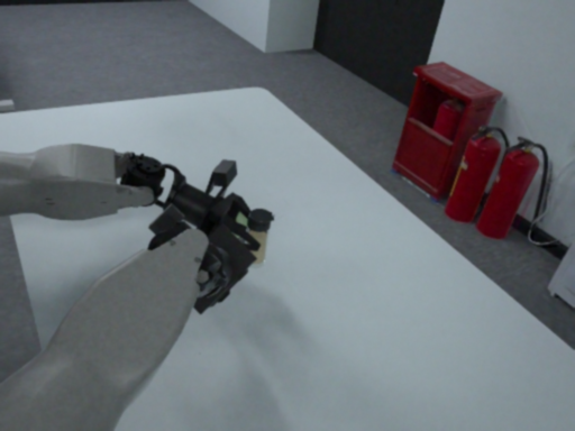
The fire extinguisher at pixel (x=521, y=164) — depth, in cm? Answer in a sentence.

It's roughly 229.6 cm from the lens.

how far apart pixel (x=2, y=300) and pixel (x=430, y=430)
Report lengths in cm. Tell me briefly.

Straight line: 165.2 cm.

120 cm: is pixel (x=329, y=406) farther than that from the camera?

No.

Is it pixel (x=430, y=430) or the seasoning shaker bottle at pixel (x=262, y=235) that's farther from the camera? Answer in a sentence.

The seasoning shaker bottle at pixel (x=262, y=235) is farther.

